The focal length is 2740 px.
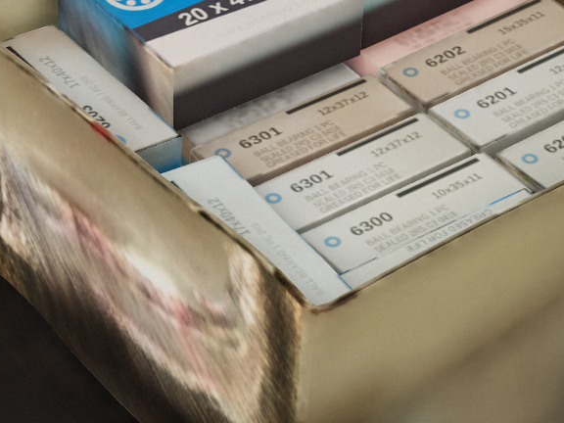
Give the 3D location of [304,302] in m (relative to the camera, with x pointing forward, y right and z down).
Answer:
(0.496, 0.004, 0.016)

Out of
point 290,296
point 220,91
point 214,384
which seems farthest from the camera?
point 220,91

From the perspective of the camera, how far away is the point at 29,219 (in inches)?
22.86

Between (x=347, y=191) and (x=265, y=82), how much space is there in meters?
0.035

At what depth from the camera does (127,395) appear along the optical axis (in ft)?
1.876

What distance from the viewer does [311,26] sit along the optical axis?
0.582 meters

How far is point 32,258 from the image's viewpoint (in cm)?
58.8

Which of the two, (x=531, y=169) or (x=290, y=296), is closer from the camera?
(x=290, y=296)

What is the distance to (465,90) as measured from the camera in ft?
1.937

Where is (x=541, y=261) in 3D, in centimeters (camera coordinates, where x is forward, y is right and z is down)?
(53.0, 5.0, 1.0)

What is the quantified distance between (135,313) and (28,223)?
3.9 cm

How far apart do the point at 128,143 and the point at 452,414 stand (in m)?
0.087

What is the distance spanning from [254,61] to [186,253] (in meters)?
0.063

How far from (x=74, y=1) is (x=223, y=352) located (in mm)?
99

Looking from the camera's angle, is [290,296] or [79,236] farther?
[79,236]

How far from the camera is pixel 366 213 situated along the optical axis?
55.7 cm

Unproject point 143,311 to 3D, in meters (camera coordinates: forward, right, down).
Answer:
(0.554, -0.028, 0.020)

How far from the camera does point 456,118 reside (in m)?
0.581

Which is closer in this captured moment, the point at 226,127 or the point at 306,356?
the point at 306,356

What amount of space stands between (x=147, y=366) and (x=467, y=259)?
0.082 meters

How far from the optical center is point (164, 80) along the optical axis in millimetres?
569

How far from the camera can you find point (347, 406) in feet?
1.698

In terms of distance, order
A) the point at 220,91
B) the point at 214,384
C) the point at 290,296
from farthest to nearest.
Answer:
the point at 220,91 > the point at 214,384 > the point at 290,296
